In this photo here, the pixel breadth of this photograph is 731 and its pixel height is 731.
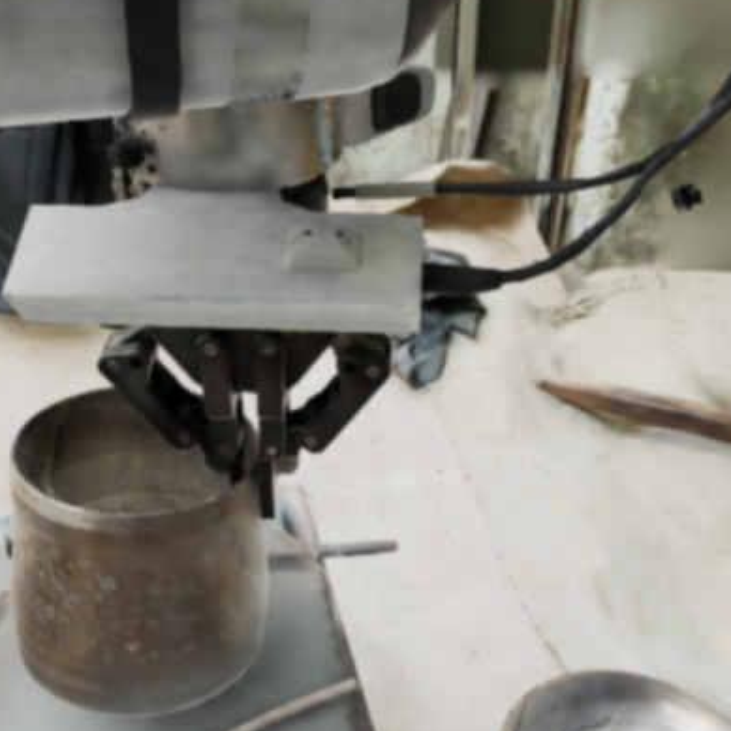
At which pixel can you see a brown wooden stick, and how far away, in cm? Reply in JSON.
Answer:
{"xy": [636, 412], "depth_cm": 124.5}

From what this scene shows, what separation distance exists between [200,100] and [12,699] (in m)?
0.41

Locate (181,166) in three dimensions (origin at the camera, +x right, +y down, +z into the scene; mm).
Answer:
(-65, -70, 360)

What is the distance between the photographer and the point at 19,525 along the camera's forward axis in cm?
46.2

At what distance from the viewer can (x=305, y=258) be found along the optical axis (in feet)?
1.05

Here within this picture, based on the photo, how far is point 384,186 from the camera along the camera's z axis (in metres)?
0.40

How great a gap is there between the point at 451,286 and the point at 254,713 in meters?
0.31

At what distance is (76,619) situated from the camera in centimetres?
45.6

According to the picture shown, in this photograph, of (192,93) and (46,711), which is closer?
(192,93)

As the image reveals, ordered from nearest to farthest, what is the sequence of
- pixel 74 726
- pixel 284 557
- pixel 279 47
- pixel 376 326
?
pixel 279 47
pixel 376 326
pixel 74 726
pixel 284 557

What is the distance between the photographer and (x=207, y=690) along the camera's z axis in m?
0.49

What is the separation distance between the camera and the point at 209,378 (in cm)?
43.8

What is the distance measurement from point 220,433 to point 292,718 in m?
0.18

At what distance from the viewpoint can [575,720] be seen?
877mm

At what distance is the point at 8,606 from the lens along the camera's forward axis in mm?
610

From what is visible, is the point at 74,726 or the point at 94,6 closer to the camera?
the point at 94,6

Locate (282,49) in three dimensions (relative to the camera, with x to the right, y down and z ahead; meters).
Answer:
(-0.021, -0.078, 0.255)

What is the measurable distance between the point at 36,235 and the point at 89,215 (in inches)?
0.73
